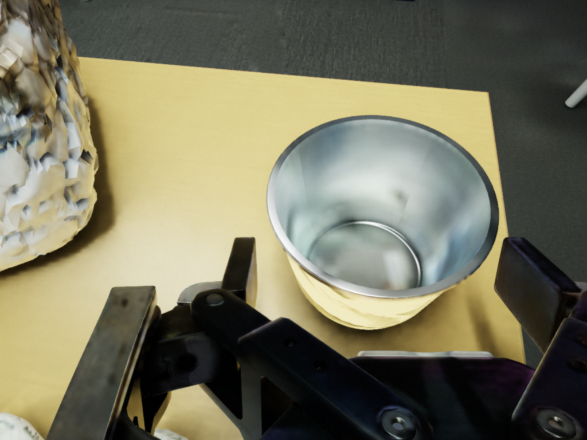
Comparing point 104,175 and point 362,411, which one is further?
point 104,175

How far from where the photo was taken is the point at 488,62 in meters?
1.460

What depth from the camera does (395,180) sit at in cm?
19.8

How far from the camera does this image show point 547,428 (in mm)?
73

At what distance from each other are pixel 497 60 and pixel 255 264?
1.568 metres

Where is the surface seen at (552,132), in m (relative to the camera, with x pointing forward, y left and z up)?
(1.276, -0.731, 0.247)

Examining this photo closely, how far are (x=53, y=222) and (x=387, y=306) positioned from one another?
0.446 feet

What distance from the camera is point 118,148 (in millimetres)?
249

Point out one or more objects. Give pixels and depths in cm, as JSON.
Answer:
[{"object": "steel cup", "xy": [399, 234], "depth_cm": 21.2}]

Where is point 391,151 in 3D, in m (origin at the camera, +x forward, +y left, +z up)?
(0.188, -0.041, 0.029)

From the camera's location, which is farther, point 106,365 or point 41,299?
point 41,299

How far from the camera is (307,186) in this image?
190 millimetres

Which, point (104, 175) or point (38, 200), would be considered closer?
point (38, 200)

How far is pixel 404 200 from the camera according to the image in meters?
0.202

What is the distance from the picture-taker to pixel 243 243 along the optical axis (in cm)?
15.0

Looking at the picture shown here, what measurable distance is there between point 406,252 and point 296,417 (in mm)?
135

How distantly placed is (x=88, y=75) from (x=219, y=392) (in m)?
0.244

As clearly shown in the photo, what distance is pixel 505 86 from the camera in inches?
54.80
